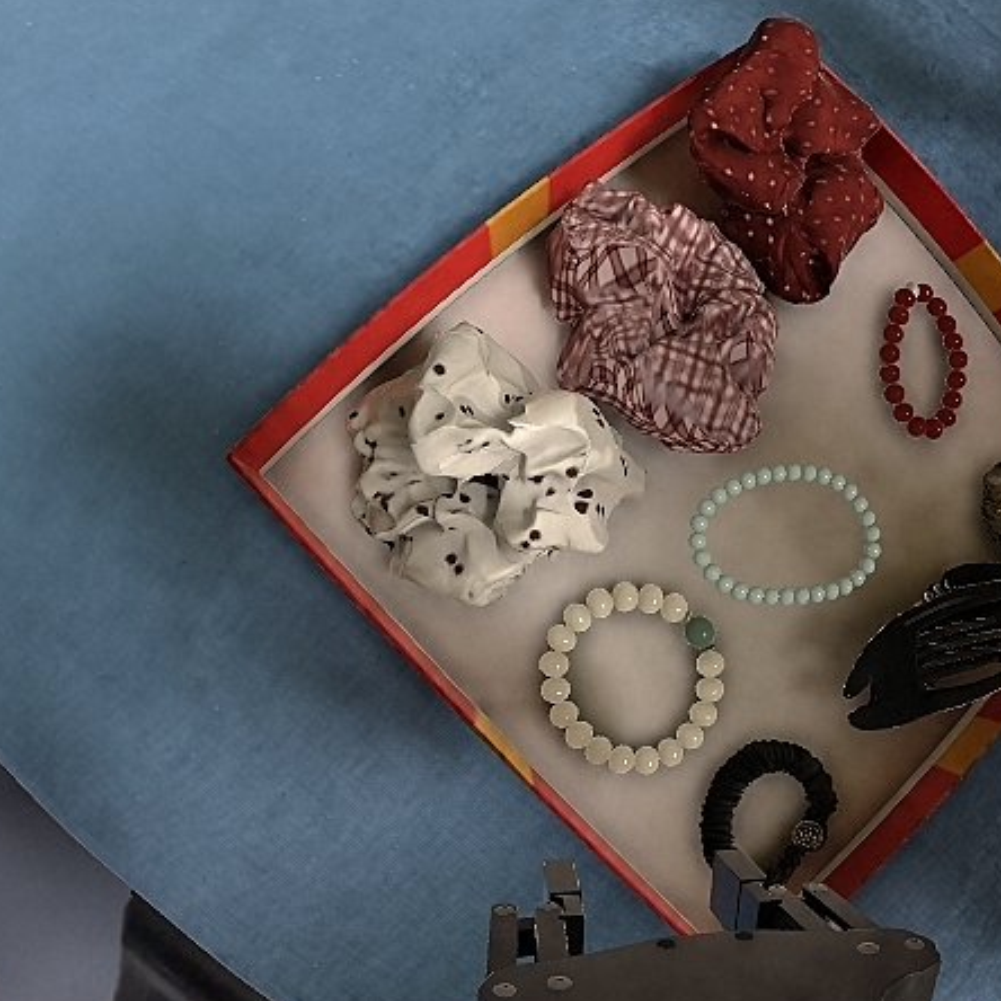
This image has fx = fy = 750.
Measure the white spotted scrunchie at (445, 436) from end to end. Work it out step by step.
Real size ≈ 7.8 cm
Endpoints: (396, 378), (554, 560)
Size in pixels = √((554 - 396)² + (560 - 378)²) = 241 px
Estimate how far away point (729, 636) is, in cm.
26.1
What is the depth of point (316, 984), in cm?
26.0
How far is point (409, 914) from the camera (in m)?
0.261
